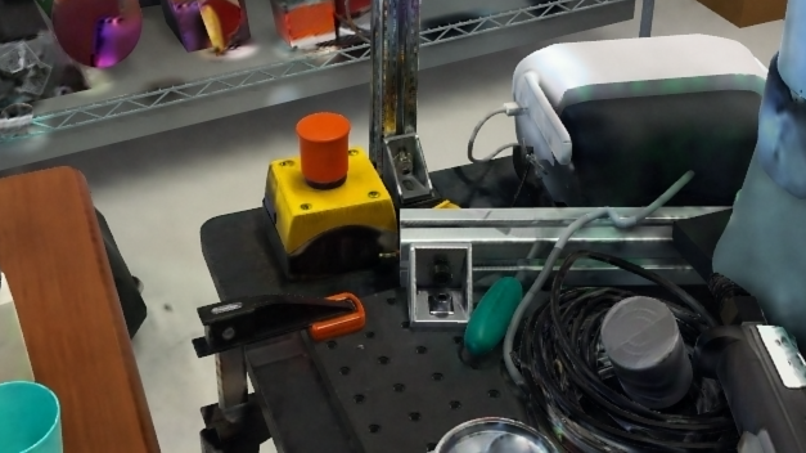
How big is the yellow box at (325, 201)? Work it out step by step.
Physical size ≈ 11.3 cm
Opposite edges: (306, 117), (341, 273)
Size in the image = √((341 - 306)² + (273 - 117)²) = 160 px
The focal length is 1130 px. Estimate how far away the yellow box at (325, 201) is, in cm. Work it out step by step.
Depth = focal length × physical size / size in the image = 1130 × 11.3 / 160 = 79.8 cm
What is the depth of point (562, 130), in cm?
77.6
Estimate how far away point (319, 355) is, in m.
0.700
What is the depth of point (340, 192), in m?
0.778
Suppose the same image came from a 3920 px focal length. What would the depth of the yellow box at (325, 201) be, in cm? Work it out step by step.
Depth = focal length × physical size / size in the image = 3920 × 11.3 / 160 = 276.9 cm
